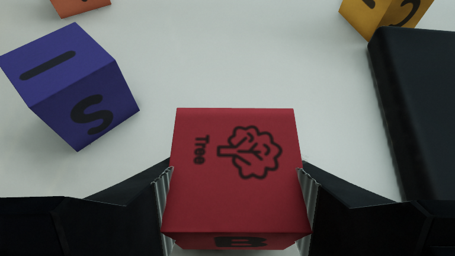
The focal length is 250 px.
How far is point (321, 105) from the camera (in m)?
0.189
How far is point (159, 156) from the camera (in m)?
0.166
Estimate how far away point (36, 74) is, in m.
0.138
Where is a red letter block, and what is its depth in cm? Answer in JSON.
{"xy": [215, 195], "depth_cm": 8.7}
